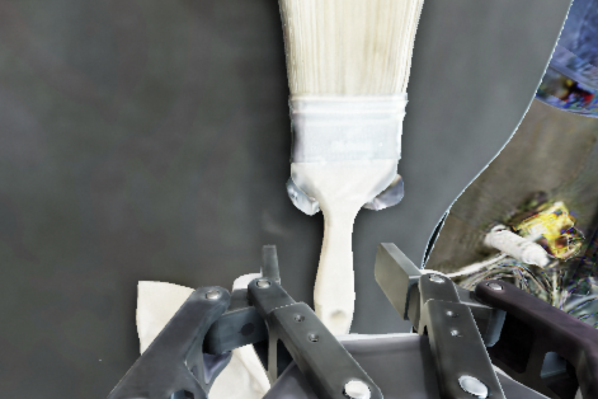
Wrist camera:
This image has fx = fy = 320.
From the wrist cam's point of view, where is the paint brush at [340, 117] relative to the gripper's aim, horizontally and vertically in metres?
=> 0.005 m to the right / 0.072 m up.
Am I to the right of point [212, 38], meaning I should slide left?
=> Yes.
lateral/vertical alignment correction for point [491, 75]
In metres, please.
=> 0.086 m to the right / 0.092 m up.
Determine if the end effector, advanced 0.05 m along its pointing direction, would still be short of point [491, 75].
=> No.
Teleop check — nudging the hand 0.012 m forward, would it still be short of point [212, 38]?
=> Yes.
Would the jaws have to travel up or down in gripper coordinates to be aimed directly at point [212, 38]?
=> Up.
